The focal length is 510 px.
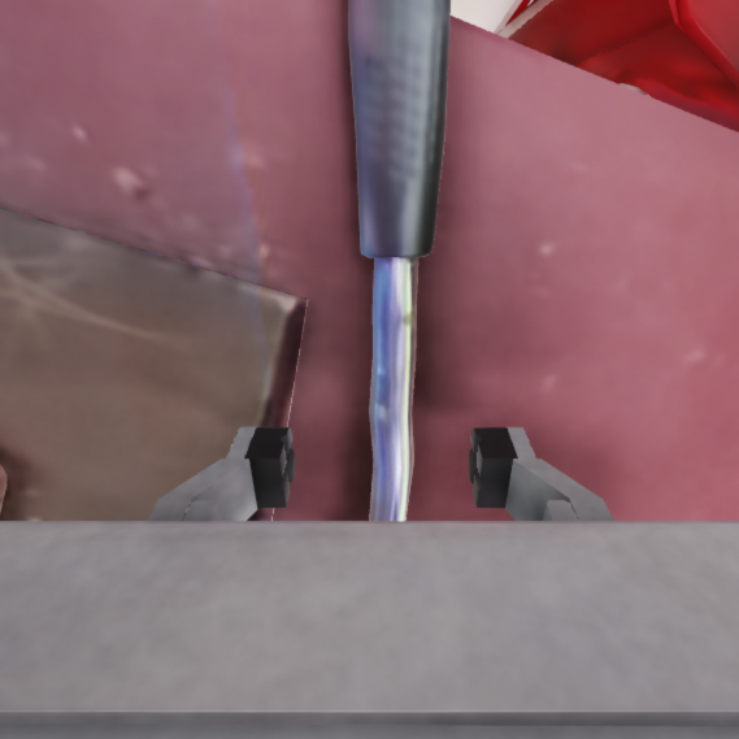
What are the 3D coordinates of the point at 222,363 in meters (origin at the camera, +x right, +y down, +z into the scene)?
(-0.046, -0.002, 0.162)

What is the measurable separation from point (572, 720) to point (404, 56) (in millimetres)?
133

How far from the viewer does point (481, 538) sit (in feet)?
0.32

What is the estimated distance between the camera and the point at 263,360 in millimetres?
161

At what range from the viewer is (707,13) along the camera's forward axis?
324mm

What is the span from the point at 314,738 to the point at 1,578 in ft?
0.21

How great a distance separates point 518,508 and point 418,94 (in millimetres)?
108

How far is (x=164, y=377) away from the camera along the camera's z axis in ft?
0.54

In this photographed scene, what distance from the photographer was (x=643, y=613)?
82 millimetres

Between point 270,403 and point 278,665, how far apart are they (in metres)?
0.10

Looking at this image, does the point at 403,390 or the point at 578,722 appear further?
the point at 403,390

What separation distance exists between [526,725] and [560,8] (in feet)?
1.72

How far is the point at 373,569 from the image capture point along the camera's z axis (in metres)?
0.09

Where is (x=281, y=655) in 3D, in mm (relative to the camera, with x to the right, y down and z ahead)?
(-14, 44, 78)

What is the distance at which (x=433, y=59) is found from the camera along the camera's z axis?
121 mm

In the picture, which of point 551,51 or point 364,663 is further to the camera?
point 551,51

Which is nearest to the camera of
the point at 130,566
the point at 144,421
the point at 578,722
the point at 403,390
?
the point at 578,722

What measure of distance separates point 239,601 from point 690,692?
71mm

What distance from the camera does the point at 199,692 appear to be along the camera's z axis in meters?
0.07

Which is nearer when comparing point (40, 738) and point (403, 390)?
point (40, 738)

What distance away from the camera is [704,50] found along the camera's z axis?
33.3 cm

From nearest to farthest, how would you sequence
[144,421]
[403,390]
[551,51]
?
[403,390], [144,421], [551,51]

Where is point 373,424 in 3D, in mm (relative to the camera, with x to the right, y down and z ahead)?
(1, 16, 151)
